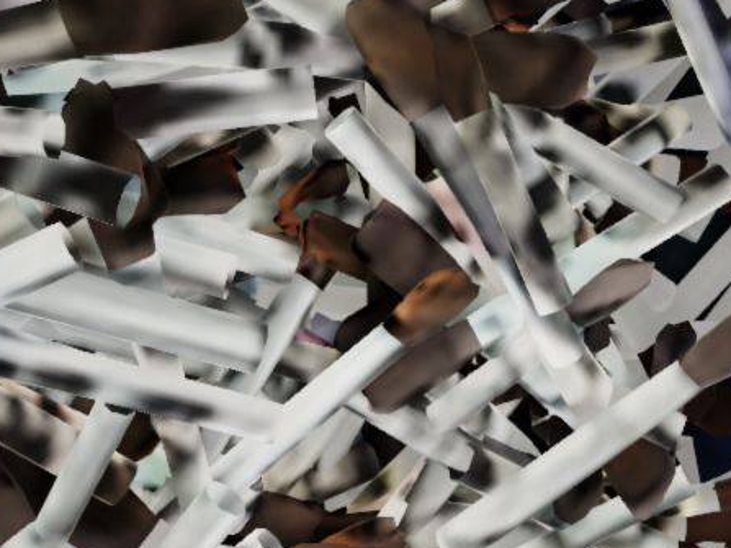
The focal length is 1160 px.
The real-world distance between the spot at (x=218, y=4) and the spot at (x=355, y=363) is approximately 0.03 m.
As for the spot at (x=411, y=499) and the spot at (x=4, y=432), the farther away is the spot at (x=411, y=499).
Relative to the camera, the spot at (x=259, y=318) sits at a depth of 0.11 m.
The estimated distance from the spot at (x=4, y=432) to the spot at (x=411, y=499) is 0.04 m.
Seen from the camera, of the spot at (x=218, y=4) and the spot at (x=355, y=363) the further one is the spot at (x=355, y=363).
